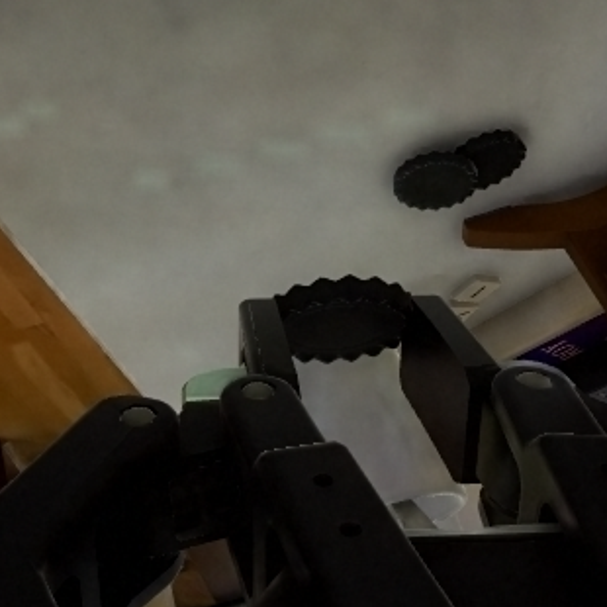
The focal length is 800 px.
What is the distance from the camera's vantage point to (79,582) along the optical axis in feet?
0.315

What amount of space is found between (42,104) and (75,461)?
0.165 metres

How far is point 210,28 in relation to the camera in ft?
0.757

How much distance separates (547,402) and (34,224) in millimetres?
215

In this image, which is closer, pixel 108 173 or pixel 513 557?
pixel 513 557

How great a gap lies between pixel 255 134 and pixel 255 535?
195mm

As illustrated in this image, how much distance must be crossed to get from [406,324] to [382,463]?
0.219 m

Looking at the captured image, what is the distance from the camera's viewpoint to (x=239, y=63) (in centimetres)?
24.6

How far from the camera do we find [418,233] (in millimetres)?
370

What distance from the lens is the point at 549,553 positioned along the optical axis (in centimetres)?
9.6

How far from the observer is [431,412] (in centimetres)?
15.6

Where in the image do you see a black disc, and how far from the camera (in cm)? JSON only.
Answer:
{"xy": [345, 333], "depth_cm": 17.3}

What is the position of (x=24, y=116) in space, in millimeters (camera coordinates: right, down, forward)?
(-87, -58, 238)

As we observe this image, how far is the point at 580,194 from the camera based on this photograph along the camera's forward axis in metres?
0.380

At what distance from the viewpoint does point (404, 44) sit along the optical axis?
261 millimetres

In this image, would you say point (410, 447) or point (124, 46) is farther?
point (410, 447)

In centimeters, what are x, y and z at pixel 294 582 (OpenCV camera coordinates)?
(-0.1, 3.0, 8.9)
